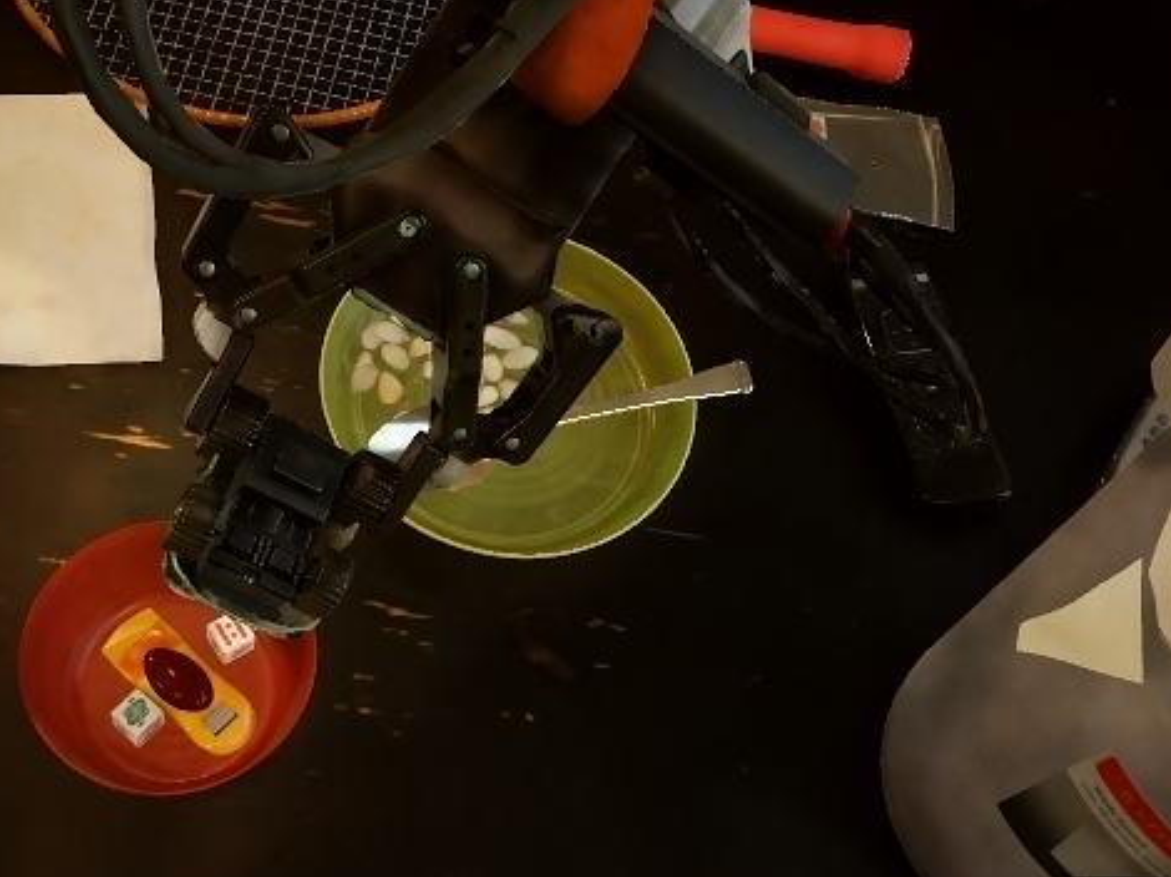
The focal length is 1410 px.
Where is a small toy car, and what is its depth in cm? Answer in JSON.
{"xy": [143, 666], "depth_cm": 60.4}
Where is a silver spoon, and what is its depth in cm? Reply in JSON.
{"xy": [736, 374], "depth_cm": 69.4}
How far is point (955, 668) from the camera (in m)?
0.570
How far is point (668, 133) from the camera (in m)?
0.371
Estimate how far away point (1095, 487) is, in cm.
72.8
